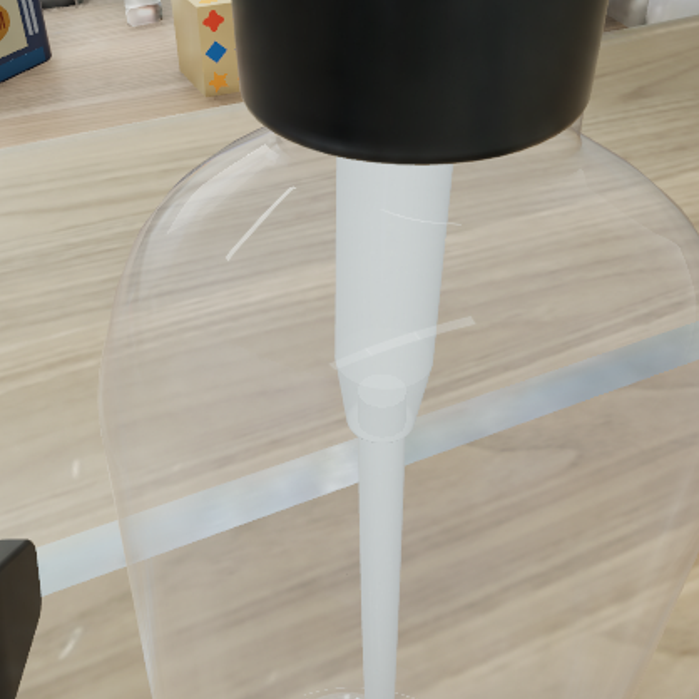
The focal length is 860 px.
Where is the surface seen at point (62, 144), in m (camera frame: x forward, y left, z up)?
(0.421, 0.143, 0.102)

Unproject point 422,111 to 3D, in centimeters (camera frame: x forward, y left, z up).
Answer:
(6.4, -0.5, 1.8)

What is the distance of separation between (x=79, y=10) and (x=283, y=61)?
724 mm

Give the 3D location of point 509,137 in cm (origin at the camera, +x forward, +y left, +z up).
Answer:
(6.7, -1.2, 1.6)

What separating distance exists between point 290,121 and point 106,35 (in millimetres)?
656

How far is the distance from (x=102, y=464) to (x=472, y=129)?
0.689 feet

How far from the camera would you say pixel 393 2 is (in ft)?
0.193

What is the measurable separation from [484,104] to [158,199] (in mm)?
331

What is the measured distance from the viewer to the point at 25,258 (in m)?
0.339

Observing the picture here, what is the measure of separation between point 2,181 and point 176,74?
23.7 centimetres

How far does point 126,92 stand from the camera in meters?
0.569

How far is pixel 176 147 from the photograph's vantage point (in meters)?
0.418

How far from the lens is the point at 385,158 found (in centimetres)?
6.7

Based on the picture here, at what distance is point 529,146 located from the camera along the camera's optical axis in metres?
0.069

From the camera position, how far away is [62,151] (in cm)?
41.5

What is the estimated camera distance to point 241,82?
0.074m

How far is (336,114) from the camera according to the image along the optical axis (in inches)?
2.57
